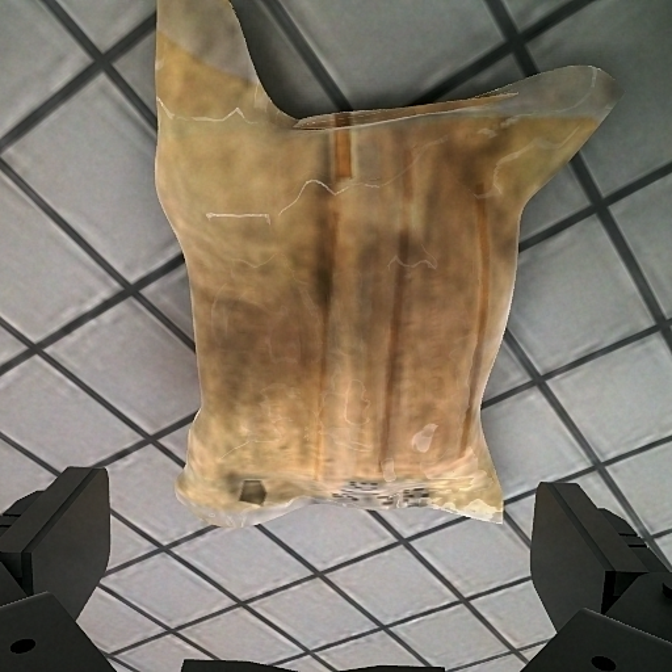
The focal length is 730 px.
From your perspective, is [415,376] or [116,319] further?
[116,319]

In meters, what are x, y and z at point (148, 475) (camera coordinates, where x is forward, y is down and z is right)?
(0.250, 0.048, -0.064)

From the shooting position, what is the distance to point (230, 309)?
0.17 m

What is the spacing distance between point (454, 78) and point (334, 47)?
0.091 ft

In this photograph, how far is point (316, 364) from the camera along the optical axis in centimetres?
17.1

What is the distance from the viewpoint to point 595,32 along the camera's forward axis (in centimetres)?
15.6

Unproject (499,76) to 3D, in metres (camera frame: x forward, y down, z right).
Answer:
(0.162, -0.057, 0.036)

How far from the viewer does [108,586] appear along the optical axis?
11.52 inches

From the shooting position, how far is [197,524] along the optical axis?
0.27m

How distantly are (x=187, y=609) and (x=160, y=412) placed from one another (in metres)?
0.12

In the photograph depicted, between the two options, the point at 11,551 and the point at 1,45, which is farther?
the point at 1,45

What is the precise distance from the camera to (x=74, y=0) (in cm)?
15.3

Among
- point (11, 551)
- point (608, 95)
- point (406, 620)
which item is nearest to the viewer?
point (11, 551)

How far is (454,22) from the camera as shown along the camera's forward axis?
0.509ft

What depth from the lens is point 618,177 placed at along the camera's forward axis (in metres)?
0.18

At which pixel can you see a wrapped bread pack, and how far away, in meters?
(364, 368), 0.171 meters

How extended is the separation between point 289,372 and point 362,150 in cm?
5.7

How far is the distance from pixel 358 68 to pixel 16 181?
0.289 ft
